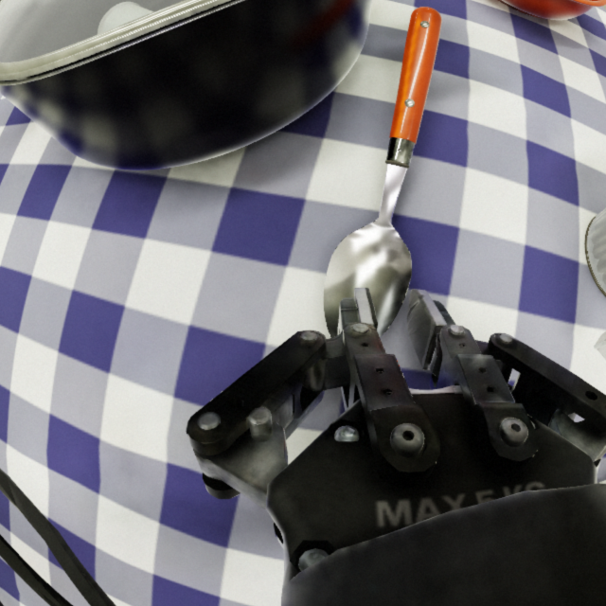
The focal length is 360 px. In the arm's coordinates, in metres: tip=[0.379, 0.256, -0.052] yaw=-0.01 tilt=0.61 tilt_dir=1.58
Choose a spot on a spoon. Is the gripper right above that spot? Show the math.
Spoon: pixel (390, 276)
Where the gripper would land: (385, 307)
Offset right in the image ≈ 0.003 m
Offset up in the image ≈ 0.016 m
Image right, in the arm's axes = (cos(yaw), sin(yaw)) = (cos(-0.01), sin(-0.01)) = (1.000, -0.010)
Image up, in the arm's axes = (-sin(yaw), cos(yaw)) = (0.010, 1.000)
Move = offset right × image right + offset up × image up = 0.003 × (1.000, -0.010) + 0.016 × (0.010, 1.000) = (0.003, 0.016) m
Goal = tip + move = (0.379, 0.256) + (0.003, 0.016) = (0.382, 0.272) m
Distance to move = √(0.003² + 0.016²) = 0.016 m
Lined up (within 0.02 m)? 0.016 < 0.02, so yes
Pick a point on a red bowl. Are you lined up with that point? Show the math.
Red bowl: pixel (527, 0)
Where the gripper would land: (385, 307)
Offset right in the image ≈ 0.137 m
Offset up in the image ≈ 0.264 m
Image right, in the arm's axes = (cos(yaw), sin(yaw)) = (cos(-0.01), sin(-0.01)) = (1.000, -0.010)
Image up, in the arm's axes = (-sin(yaw), cos(yaw)) = (0.010, 1.000)
Move = offset right × image right + offset up × image up = 0.137 × (1.000, -0.010) + 0.264 × (0.010, 1.000) = (0.140, 0.263) m
Goal = tip + move = (0.379, 0.256) + (0.140, 0.263) = (0.519, 0.519) m
Distance to move = √(0.140² + 0.263²) = 0.298 m
Lined up (within 0.02 m)? 0.298 ≥ 0.02, so no
